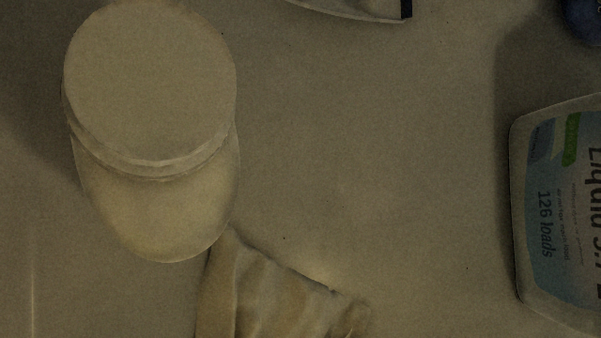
the camera and the spot at pixel (212, 33) less than 11 cm apart? no
How far does the spot at pixel (467, 165) lie from the point of view of this shot? A rough figure will do. Around 47 cm.
How far back from the lens is the spot at pixel (125, 314)? A rough figure will do. Looks like 37 cm.
Is the spot at pixel (199, 79) more in the foreground than the spot at pixel (157, 337)? yes
Assess if the spot at pixel (430, 289) is at a larger distance from the camera than the spot at pixel (233, 133). yes
Could you tell me how far apart the spot at pixel (125, 314) and the spot at pixel (430, 289) really are? A rough figure will do. Roughly 27 cm in a straight line.
Roughly how far is the spot at pixel (199, 79) from the spot at pixel (233, 133) in the actual scene? A rough figure will do. Roughly 7 cm in a straight line.
